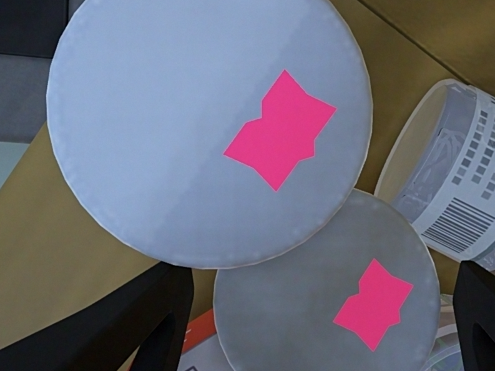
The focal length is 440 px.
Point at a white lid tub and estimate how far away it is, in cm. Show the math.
Position in the image: (380, 292)
Edge pixels: (357, 333), (395, 277)
Apparent size = √((395 − 357)² + (333 − 277)²) = 68 px
Actual size ≈ 1.7 cm
Depth = focal length × actual size / apparent size = 440 × 1.7 / 68 = 11.0 cm
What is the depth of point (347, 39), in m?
0.079
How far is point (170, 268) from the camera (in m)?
0.096
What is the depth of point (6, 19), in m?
0.665
